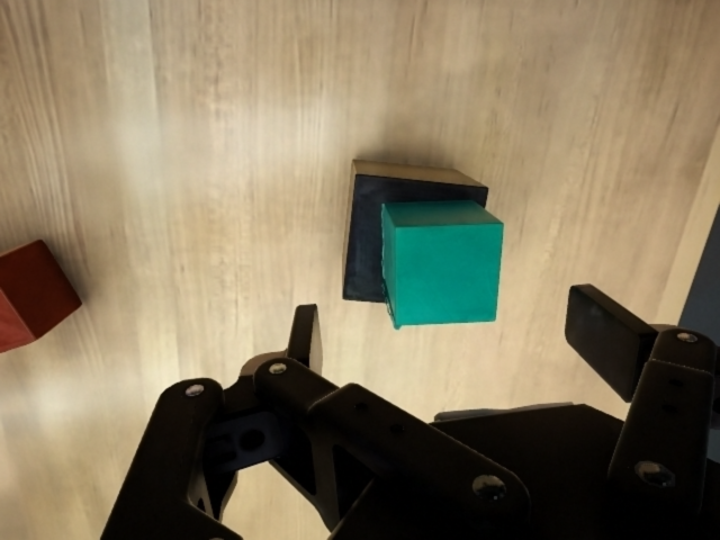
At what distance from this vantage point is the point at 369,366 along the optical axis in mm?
331

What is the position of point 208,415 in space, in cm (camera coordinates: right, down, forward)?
(-3.2, 3.1, 9.5)

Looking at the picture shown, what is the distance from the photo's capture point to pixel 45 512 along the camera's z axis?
1.200ft

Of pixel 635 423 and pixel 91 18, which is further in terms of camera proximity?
pixel 91 18

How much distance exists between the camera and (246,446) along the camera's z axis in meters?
0.105

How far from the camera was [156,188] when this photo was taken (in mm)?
281

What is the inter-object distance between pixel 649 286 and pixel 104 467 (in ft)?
1.405

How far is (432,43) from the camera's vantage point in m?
0.259

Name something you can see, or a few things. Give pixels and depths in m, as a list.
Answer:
- black cube (366, 201): 0.221 m
- green cube (457, 280): 0.188 m

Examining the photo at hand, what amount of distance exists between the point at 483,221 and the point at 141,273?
227mm

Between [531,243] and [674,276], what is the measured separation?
0.353 ft

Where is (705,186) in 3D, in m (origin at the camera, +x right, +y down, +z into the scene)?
(0.225, -0.054, 0.295)

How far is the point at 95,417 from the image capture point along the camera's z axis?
33.7cm

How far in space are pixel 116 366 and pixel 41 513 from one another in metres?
0.160

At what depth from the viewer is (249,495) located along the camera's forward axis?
0.369m

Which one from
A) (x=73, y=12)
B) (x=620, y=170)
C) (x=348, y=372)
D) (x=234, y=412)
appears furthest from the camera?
(x=348, y=372)

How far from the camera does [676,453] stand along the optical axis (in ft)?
0.233

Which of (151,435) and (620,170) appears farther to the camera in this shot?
(620,170)
